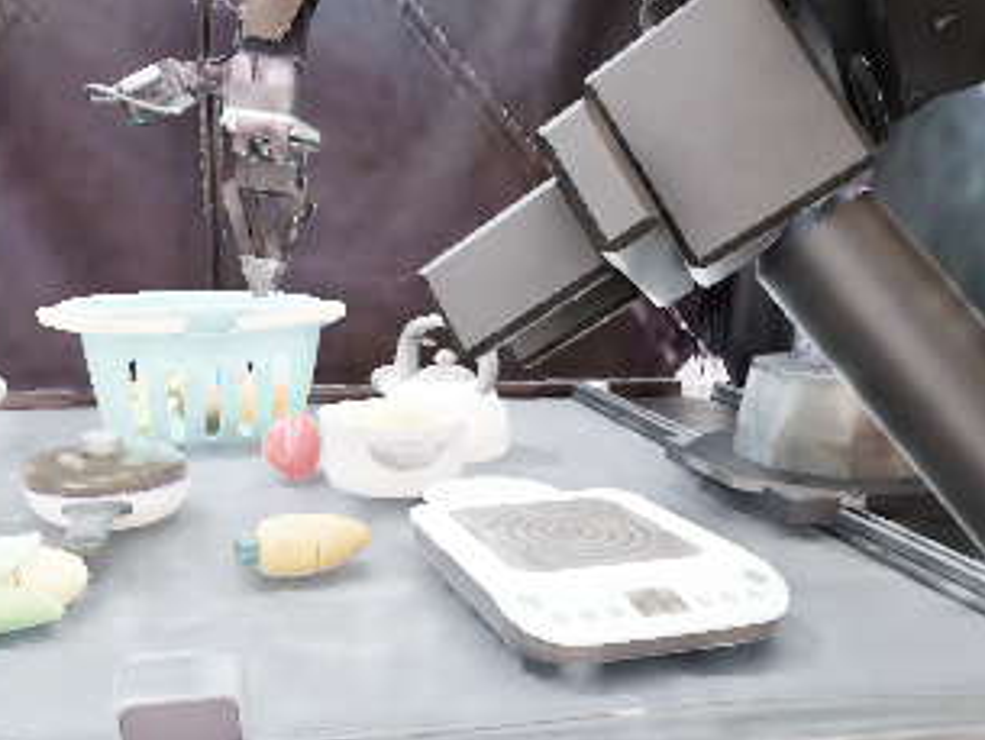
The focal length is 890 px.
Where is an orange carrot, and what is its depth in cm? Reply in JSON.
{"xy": [289, 534], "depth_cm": 51.0}
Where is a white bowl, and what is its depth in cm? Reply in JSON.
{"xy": [434, 450], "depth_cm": 65.0}
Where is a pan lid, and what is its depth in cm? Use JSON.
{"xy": [92, 463], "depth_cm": 60.4}
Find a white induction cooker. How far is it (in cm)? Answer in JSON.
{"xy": [586, 589], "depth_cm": 43.4}
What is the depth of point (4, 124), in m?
0.945
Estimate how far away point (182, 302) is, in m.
0.937
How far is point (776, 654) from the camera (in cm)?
43.7
